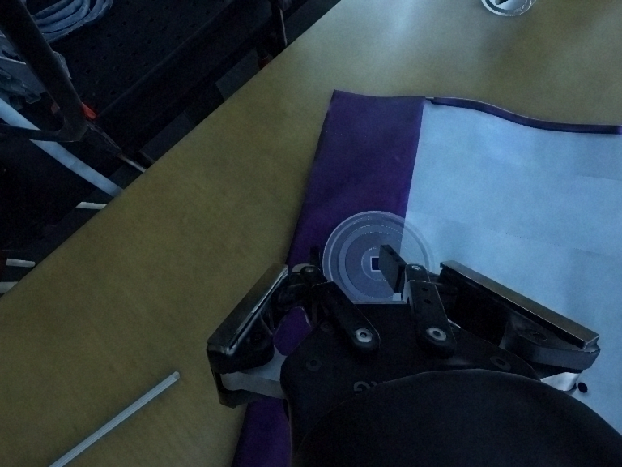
**depth of the white straw near (x=155, y=389)
a. 0.293 meters
b. 0.169 meters**
b

**depth of the light grey-blue cable near (x=59, y=152)
a. 0.400 meters
b. 0.203 meters**
b

**depth of the spot at (x=291, y=113)
a. 0.231 meters
b. 0.131 meters**
a

**depth of the spot at (x=266, y=206)
a. 0.208 meters
b. 0.130 meters**
a

**depth of the spot at (x=267, y=303)
a. 0.050 meters
b. 0.071 meters
c. 0.100 meters
d. 0.140 meters**
c

**depth of the spot at (x=32, y=200)
a. 0.625 meters
b. 0.220 meters
c. 0.312 meters
d. 0.442 meters**
b

**What's the z-distance of the spot at (x=25, y=161) from the camera?
a. 0.142 meters
b. 0.379 meters
c. 0.087 meters
d. 0.232 meters**
d

